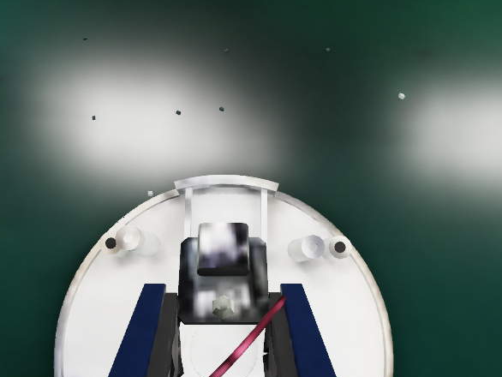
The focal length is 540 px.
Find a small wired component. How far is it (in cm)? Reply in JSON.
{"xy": [212, 272], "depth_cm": 9.0}
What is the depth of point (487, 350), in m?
0.139
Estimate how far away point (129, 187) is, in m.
0.148
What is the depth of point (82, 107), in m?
0.153
